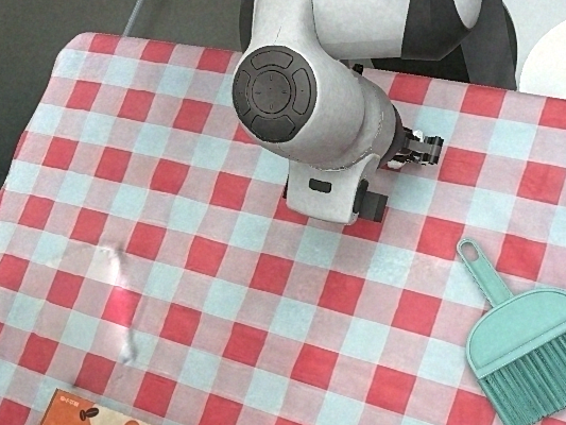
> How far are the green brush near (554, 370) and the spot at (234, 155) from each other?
42.1 centimeters.
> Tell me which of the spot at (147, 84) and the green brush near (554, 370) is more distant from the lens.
The spot at (147, 84).
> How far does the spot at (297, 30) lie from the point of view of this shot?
73.0 centimeters.
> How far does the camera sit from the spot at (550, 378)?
91.5 centimeters.
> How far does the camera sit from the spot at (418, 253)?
100.6 centimeters.
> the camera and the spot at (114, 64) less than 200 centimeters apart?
Yes.
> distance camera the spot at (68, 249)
113.1 centimeters.
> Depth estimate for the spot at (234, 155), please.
111.2 centimeters.
